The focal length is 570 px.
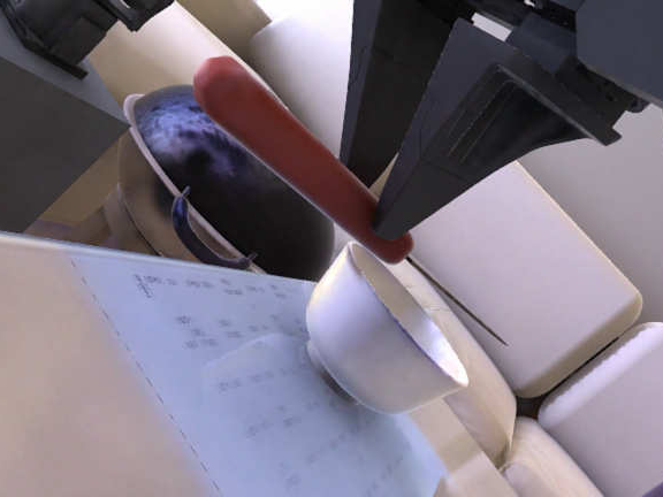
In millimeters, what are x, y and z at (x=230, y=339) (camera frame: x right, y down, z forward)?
(-55, 51, 318)

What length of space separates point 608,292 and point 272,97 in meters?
1.717

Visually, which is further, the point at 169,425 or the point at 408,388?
the point at 408,388

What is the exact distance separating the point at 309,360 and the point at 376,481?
0.091 m

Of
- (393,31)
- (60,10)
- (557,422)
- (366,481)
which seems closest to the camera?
(393,31)

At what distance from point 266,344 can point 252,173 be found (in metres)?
0.366

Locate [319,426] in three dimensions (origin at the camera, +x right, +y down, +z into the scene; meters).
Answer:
(-0.007, 0.103, 0.331)

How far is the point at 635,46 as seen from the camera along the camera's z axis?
112mm

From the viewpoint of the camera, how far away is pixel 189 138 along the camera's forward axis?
0.671 m

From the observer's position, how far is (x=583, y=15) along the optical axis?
0.401ft

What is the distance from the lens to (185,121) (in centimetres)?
68.4

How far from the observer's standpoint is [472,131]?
17.0 centimetres

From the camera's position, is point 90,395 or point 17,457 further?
point 90,395

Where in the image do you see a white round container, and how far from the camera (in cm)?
(382, 334), 34.2 cm

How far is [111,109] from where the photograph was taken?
528 millimetres

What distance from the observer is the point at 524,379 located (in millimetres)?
1645

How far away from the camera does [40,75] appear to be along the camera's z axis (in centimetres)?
45.4
